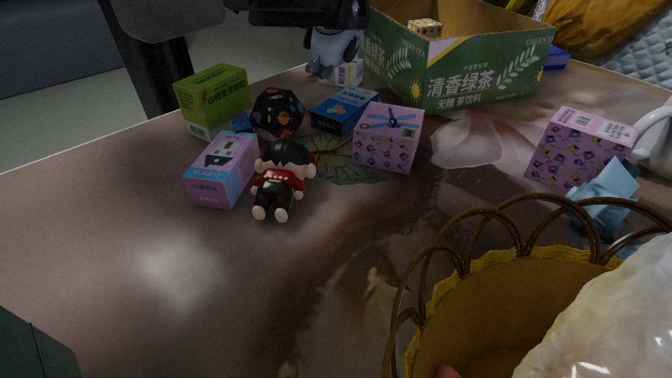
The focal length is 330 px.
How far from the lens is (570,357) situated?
16.0 cm

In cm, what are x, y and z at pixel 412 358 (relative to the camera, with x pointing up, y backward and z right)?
(-9.0, -17.4, 4.1)

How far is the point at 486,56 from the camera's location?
0.445 m

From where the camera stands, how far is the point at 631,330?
0.145 m

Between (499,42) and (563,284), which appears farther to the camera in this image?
(499,42)

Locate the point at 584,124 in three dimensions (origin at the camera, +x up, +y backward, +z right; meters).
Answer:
(0.062, -0.316, 0.239)

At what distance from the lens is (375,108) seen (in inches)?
15.46

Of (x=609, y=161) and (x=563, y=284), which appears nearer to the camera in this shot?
(x=563, y=284)

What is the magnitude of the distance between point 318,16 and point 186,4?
41.9 centimetres

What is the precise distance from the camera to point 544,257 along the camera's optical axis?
8.71 inches

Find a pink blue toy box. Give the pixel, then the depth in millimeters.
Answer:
(226, 162), 327 millimeters

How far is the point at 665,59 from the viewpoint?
626 millimetres

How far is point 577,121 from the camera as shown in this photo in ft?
1.054

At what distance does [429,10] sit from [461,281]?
2.174 feet

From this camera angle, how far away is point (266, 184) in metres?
0.312

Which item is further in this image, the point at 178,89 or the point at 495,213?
the point at 178,89

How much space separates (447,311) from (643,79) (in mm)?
761

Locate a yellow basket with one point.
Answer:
(499, 321)

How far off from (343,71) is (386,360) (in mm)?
467
